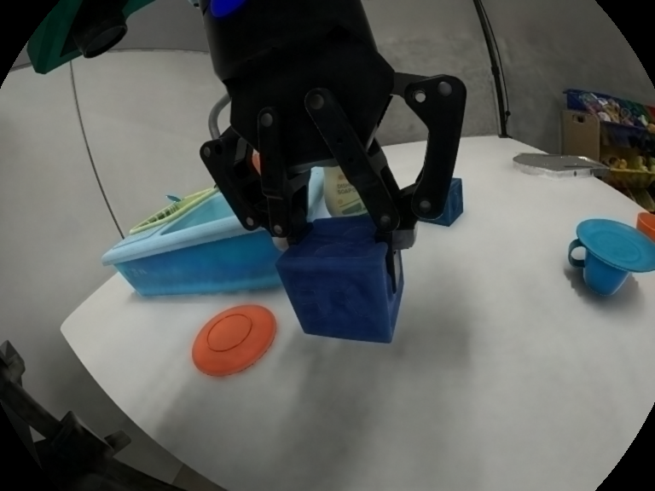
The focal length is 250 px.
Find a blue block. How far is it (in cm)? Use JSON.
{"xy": [344, 265], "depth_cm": 10.7}
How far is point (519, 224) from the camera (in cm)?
26.6
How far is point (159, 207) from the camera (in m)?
0.682
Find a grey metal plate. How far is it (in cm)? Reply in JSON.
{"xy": [546, 167], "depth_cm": 37.0}
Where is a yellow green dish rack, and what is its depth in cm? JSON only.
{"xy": [199, 199], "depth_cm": 39.8}
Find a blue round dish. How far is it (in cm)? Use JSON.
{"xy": [599, 242], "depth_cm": 12.8}
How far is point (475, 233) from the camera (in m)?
0.278
